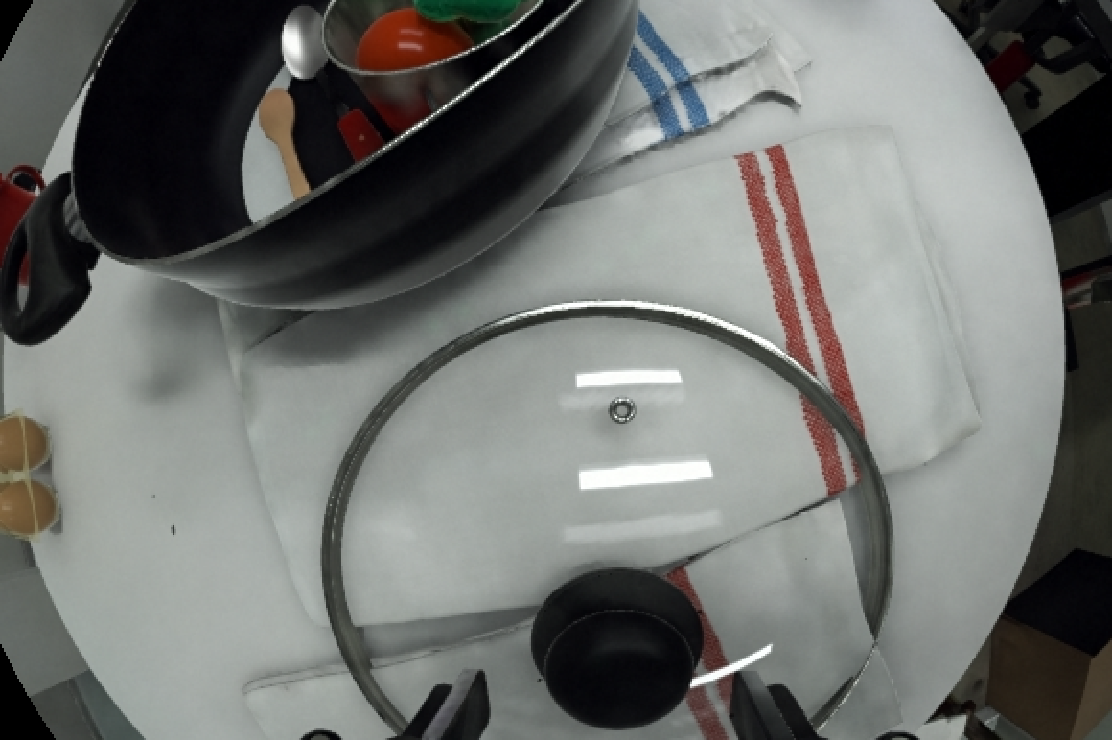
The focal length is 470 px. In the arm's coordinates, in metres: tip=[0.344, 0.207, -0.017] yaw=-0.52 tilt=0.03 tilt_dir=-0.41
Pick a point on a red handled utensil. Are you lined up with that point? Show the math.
Red handled utensil: pixel (307, 56)
Going straight down, the gripper lands at: (608, 647)
Error right in the picture ≈ -0.170 m
Error up in the picture ≈ 0.273 m
Picture right, in the arm's axes = (cos(yaw), sin(yaw)) = (cos(-0.52), sin(-0.52)) = (0.868, -0.497)
Picture up, in the arm's axes = (-sin(yaw), cos(yaw)) = (0.497, 0.868)
Move = error right * picture right + error up * picture up = -0.170 * (0.868, -0.497) + 0.273 * (0.497, 0.868) = (-0.012, 0.321) m
Target = tip + move = (0.344, 0.207) + (-0.012, 0.321) = (0.332, 0.528) m
Length of the move = sqrt((-0.012)^2 + 0.321^2) = 0.321 m
Lined up (within 0.02 m)? 0.321 >= 0.02, so no
